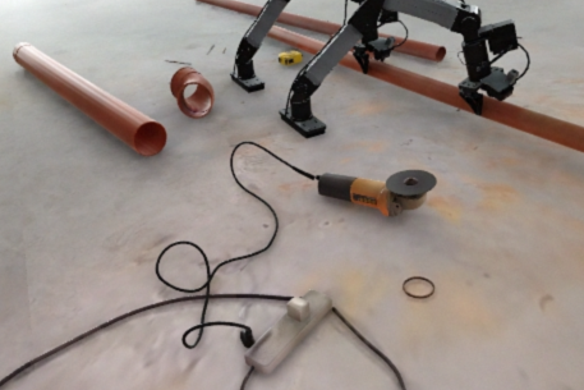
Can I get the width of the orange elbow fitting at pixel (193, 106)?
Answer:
about 0.4 feet
